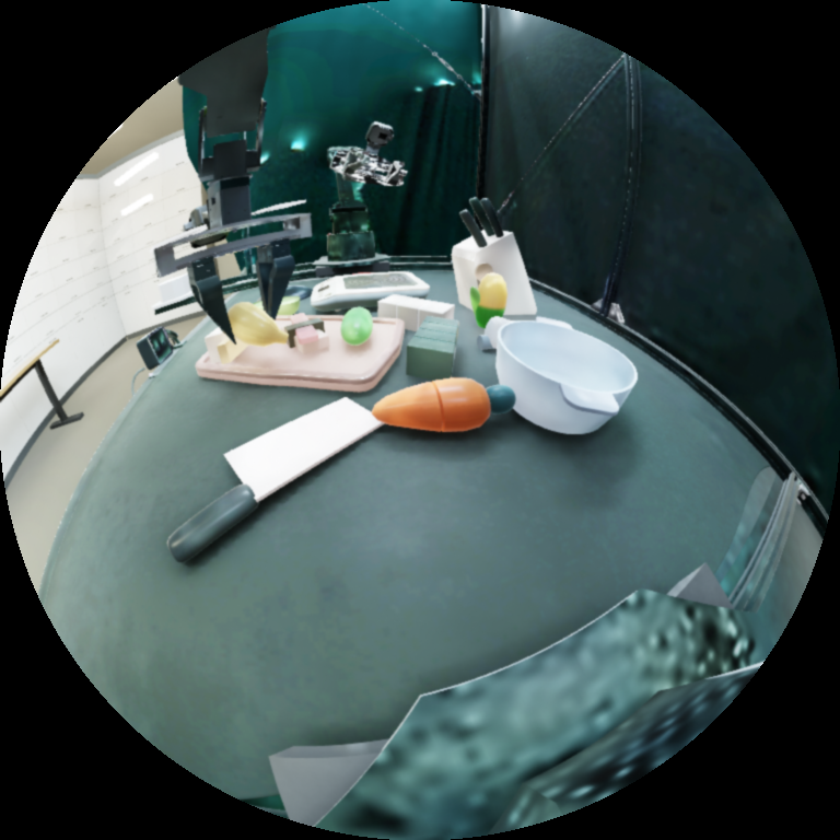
Figure out the length of the orange carrot.
0.096m
Say the depth of the light blue container near column 550, row 386.
0.170m
The orange carrot less wide than 0.015m?
no
Need the closer of the orange carrot and the dark green box near column 431, row 337 to the camera.
the orange carrot
Measure the orange carrot near column 471, row 407 to the light blue container near column 550, row 386, straight line.
0.053m
